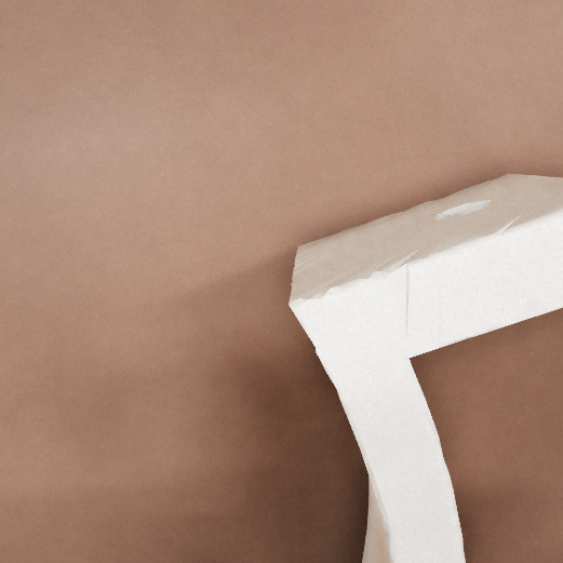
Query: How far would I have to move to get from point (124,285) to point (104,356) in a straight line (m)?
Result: 0.010 meters
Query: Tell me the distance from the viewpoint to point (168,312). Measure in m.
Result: 0.069 meters
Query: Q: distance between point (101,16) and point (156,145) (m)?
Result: 0.016 meters
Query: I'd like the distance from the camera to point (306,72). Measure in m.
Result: 0.061 meters
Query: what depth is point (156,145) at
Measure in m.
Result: 0.064 meters
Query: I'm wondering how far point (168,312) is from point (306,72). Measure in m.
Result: 0.036 meters
